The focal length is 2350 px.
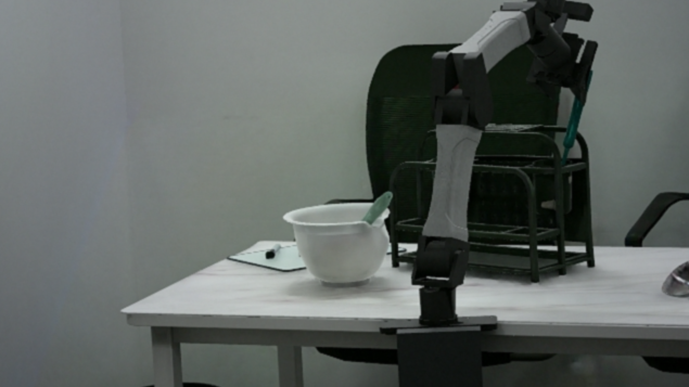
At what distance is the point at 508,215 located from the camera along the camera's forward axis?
452.2 cm

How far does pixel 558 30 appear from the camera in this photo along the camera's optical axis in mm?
4275

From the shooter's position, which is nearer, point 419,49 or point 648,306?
point 648,306

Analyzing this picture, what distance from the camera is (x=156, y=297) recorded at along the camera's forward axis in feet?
14.22

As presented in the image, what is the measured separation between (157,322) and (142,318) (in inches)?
1.19

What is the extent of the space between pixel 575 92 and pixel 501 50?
0.883ft

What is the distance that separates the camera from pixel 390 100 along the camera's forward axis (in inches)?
217.63

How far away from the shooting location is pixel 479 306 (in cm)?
410.4

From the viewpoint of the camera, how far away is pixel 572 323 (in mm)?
3931

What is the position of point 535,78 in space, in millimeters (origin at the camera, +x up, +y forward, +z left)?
(212, 4323, -352)

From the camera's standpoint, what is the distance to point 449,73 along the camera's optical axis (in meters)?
4.01

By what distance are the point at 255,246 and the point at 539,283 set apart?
772 mm

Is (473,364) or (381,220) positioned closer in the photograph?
(473,364)

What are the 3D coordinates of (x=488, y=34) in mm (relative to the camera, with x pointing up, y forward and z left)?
(276, 4061, -250)

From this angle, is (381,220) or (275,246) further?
(275,246)

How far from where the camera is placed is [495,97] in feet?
17.84

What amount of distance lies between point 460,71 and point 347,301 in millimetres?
483
